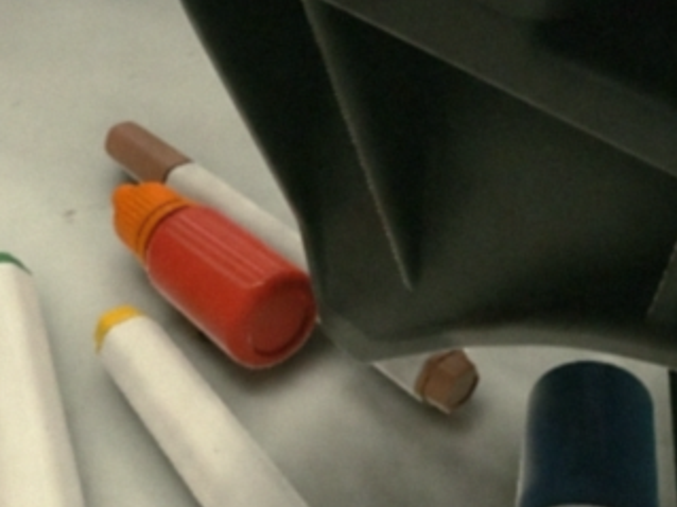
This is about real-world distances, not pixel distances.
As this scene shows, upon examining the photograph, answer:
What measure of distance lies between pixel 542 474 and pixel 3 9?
0.954ft

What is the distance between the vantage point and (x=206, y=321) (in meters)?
0.14

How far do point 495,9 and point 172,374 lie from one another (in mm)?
95

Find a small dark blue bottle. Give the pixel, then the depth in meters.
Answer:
[574,488], 0.100 meters

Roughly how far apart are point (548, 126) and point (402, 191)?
0.072 feet

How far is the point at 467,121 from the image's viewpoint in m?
0.08

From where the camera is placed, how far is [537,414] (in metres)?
0.12

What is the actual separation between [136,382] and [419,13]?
0.09 meters

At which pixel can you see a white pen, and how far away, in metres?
(35, 482), 0.113 metres

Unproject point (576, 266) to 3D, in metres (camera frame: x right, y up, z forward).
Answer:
(0.025, -0.002, 0.079)

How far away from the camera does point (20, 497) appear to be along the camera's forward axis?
11.1 centimetres

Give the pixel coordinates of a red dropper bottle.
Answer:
[236, 270]

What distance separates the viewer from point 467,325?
93 millimetres

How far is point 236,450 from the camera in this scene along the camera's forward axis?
0.382 feet

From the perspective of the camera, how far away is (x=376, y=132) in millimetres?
83

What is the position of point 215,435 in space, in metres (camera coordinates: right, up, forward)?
(-0.020, -0.029, 0.119)

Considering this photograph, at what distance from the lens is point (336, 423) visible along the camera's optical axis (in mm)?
137
